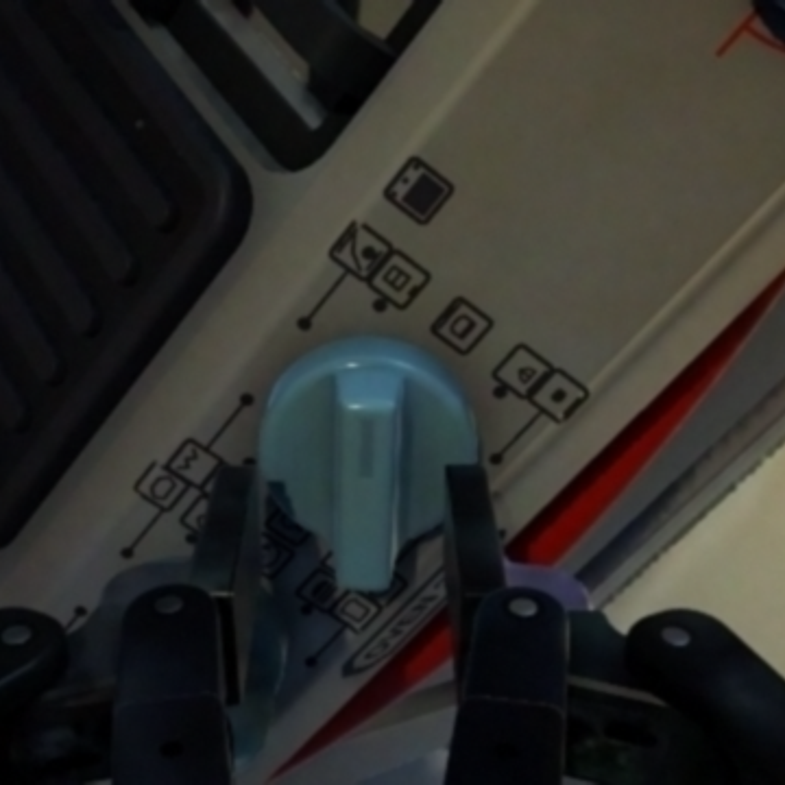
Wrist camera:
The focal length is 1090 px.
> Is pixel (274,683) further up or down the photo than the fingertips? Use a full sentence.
In the photo, pixel (274,683) appears further down.
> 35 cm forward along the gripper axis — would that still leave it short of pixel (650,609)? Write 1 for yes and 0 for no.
0
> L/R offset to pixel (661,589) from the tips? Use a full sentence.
The lateral shift required before the jaws line up with pixel (661,589) is 14.1 cm right.
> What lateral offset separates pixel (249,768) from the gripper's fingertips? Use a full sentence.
In the left-right direction, pixel (249,768) is displaced from the claw by 2.6 cm left.
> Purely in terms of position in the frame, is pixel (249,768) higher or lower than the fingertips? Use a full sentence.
In the frame, pixel (249,768) appears lower than the fingertips.
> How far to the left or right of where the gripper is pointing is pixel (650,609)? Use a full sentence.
The left-right offset of pixel (650,609) with respect to the end effector is 13.6 cm right.
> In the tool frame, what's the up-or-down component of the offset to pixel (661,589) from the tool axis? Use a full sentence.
Viewed through the wrist-mounted camera, pixel (661,589) is displaced vertically from the gripper's boresight by 21.6 cm down.
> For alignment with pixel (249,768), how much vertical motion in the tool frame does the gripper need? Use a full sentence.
The gripper's vertical error to pixel (249,768), expressed in its own frame, is 8.8 cm down.
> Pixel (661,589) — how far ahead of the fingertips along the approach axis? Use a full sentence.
The along-axis distance from the fingertips to pixel (661,589) works out to 26.9 cm.
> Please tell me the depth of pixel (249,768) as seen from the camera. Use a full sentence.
From the viewpoint of this photo, pixel (249,768) is 25.2 cm away.
